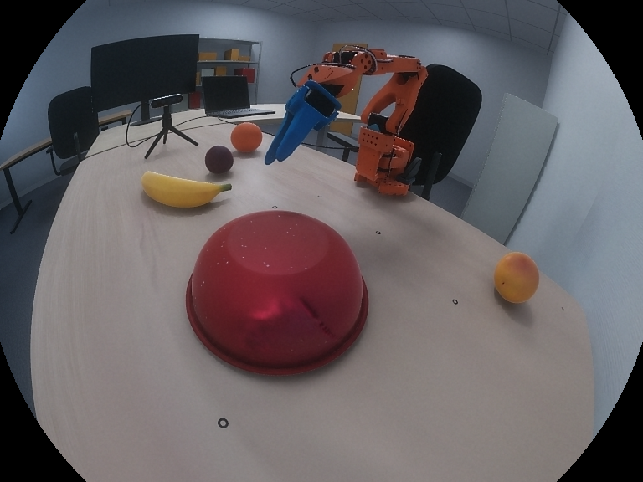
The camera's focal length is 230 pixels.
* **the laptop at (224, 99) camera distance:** 103.8 cm.
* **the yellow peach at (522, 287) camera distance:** 18.7 cm.
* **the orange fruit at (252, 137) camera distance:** 46.0 cm.
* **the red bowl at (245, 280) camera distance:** 13.5 cm.
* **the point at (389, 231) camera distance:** 30.5 cm.
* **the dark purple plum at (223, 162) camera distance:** 35.9 cm.
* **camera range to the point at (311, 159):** 50.6 cm.
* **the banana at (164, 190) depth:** 26.1 cm.
